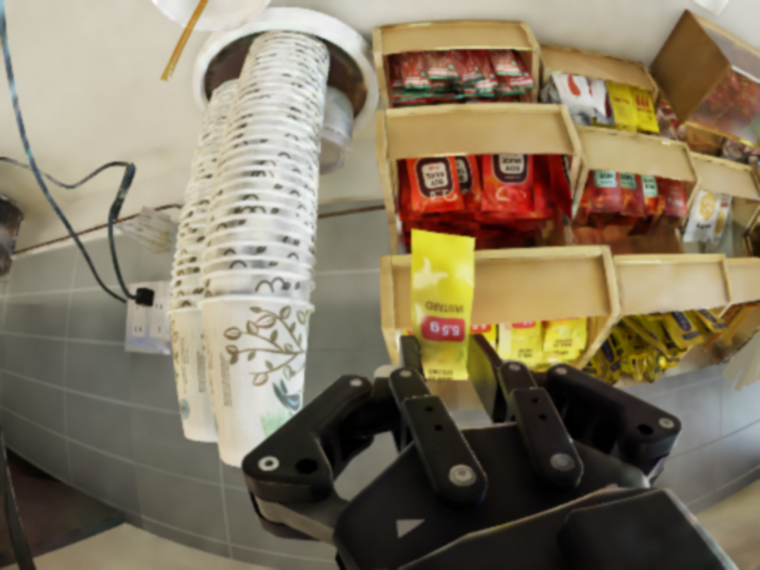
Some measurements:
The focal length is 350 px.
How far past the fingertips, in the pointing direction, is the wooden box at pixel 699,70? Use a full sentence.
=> Moving straight along its axis, the tool tip reaches the level of the wooden box at pixel 699,70 after 9.7 cm.
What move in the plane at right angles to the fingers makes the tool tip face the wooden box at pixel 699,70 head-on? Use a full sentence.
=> Getting the TCP in line with the wooden box at pixel 699,70 takes 31.6 cm to the right and 24.8 cm up.
